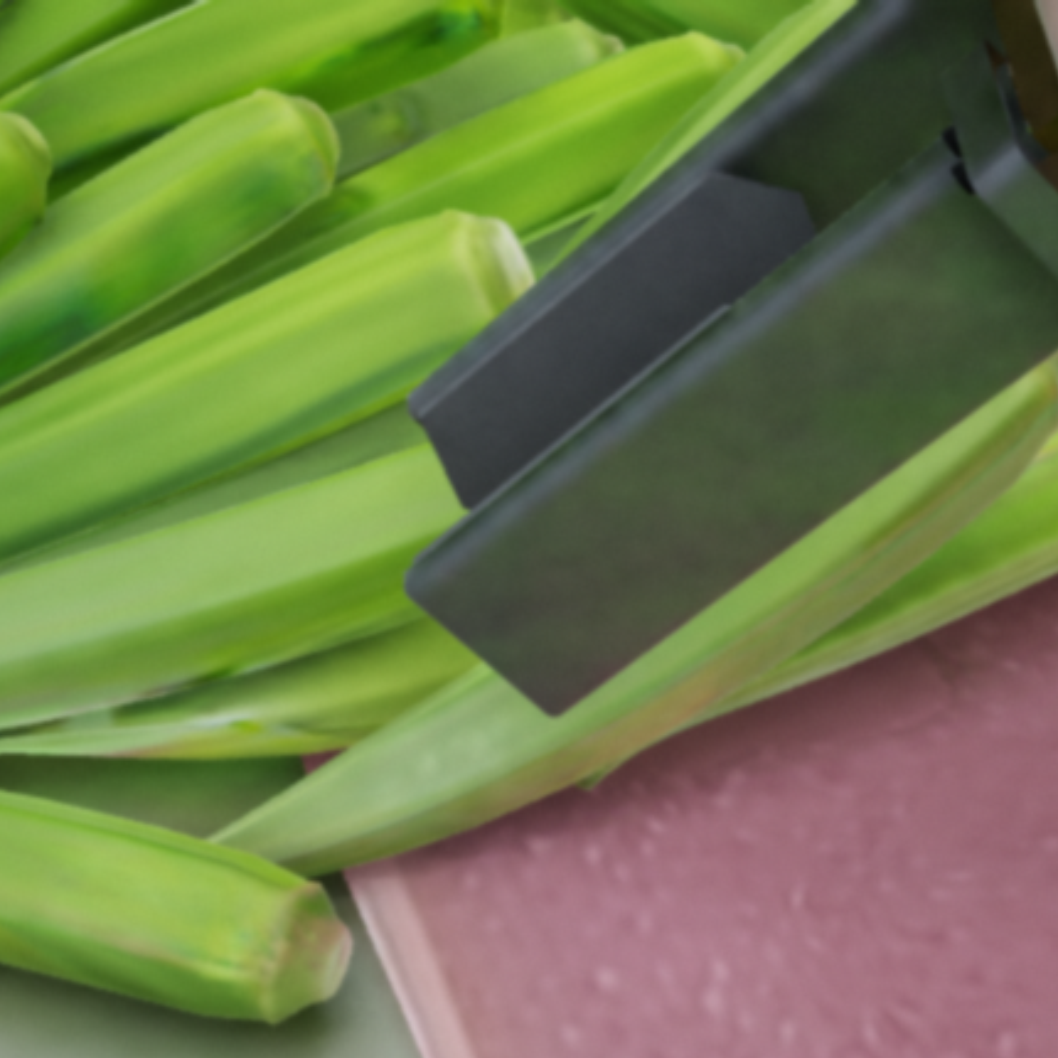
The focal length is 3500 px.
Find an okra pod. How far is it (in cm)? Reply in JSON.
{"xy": [239, 180], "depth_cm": 52.5}
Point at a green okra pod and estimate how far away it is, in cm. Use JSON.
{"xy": [6, 909], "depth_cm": 46.7}
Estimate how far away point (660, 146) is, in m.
0.555
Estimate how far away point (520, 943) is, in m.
0.487
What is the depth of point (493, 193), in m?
0.551
